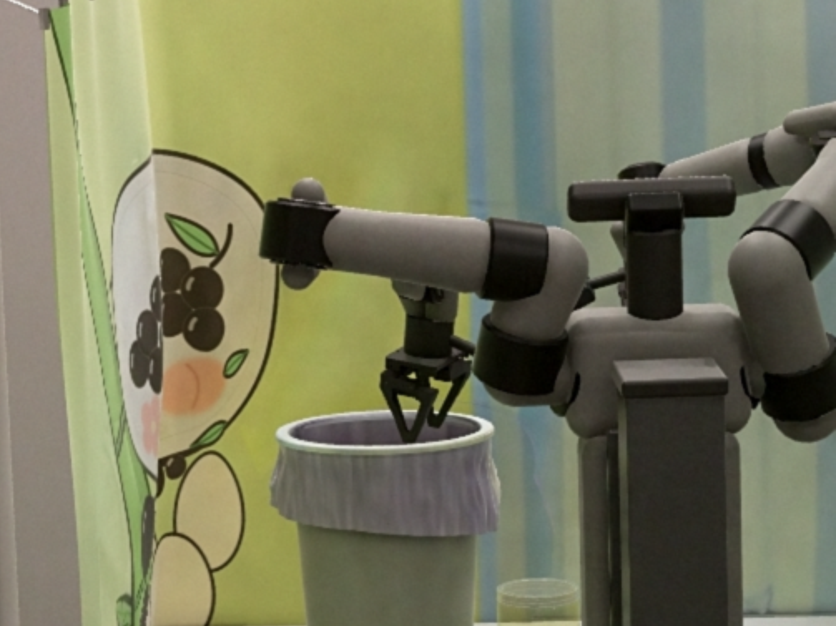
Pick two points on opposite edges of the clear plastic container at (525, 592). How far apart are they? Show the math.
Actual span ≈ 9.7 cm
Endpoints: (496, 592), (578, 592)
Apparent span = 578 − 496 = 82 px
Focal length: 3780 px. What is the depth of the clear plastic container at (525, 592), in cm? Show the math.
Distance = focal length × actual span ÷ apparent span = 3780 × 9.7 ÷ 82 = 447.1 cm
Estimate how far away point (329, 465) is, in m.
4.505
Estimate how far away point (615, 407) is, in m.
4.011
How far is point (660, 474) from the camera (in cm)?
387.9
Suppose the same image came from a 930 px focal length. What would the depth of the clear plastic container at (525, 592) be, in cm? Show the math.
Distance = focal length × actual span ÷ apparent span = 930 × 9.7 ÷ 82 = 110.0 cm
